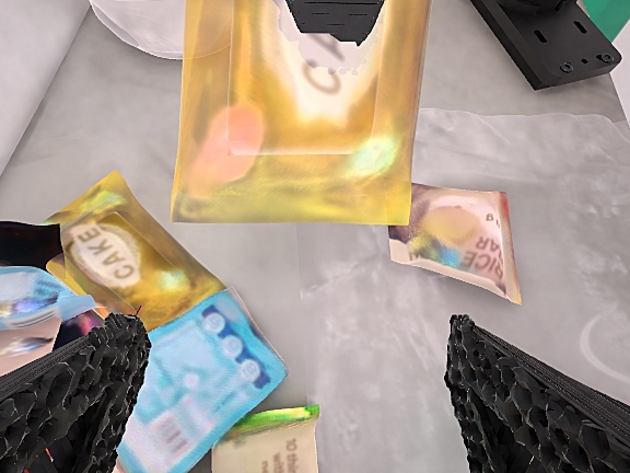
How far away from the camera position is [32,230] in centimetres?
17.8

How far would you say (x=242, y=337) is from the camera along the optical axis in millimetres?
215

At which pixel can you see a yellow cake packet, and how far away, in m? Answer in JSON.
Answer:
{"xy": [241, 145], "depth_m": 0.097}

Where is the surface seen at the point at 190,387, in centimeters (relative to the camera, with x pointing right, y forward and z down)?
(-6.8, 19.4, 8.2)

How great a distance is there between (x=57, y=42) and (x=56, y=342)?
0.814 ft

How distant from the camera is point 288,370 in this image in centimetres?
21.6

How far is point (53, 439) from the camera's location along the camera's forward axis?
62 millimetres

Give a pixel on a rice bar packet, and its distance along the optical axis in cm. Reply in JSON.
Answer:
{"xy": [448, 230], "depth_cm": 22.5}

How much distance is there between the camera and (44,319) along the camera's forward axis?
0.169 m

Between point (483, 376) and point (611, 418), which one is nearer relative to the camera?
point (611, 418)

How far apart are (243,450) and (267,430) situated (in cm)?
1.5

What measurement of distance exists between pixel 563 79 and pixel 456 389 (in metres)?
0.307

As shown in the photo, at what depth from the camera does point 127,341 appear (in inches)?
3.48

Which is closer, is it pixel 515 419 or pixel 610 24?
pixel 515 419

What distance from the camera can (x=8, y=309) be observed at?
155mm

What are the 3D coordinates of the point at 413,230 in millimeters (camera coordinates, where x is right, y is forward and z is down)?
(62, 228, -4)

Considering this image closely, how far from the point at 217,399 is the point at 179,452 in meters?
0.030

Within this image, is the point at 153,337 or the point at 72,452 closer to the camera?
the point at 72,452

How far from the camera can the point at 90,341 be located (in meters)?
0.075
